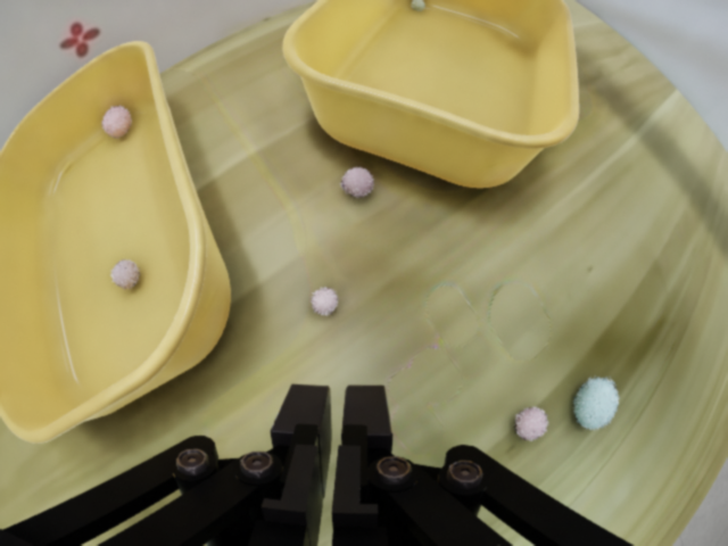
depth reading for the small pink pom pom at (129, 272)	15.8 cm.
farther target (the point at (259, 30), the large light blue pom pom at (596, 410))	The point at (259, 30).
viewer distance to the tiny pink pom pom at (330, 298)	16.0 cm.
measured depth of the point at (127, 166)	19.6 cm.
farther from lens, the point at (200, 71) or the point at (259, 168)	The point at (200, 71).
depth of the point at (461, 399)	15.6 cm.
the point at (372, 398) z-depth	6.0 cm.
